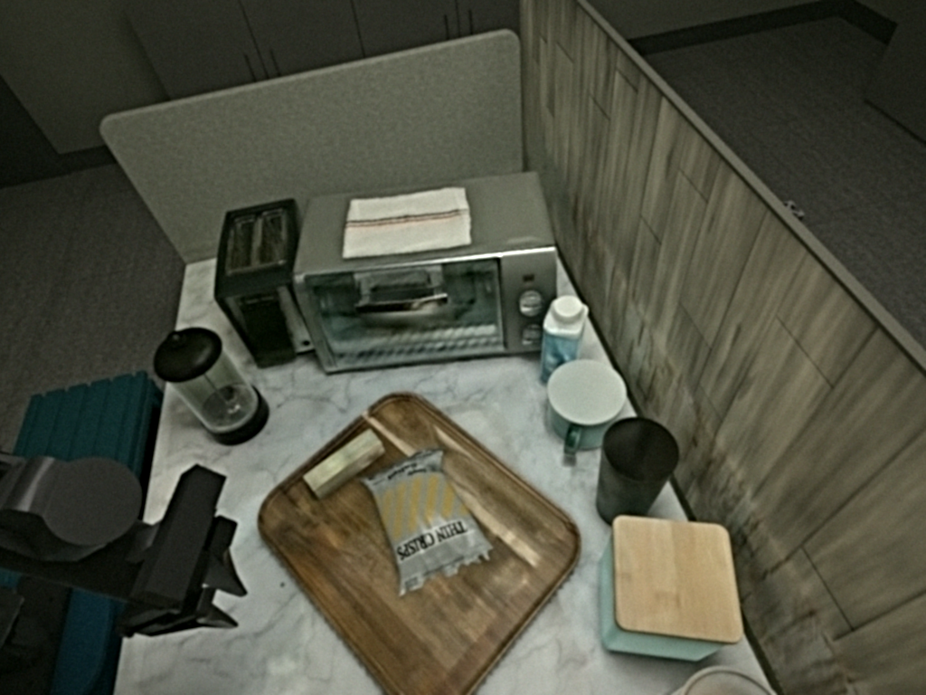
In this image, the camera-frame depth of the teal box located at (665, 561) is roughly 60 cm.
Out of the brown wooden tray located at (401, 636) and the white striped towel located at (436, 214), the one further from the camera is the white striped towel.
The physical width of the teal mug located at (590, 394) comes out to 11 cm.
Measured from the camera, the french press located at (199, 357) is 78 cm away.
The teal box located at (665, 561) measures 12 cm across.
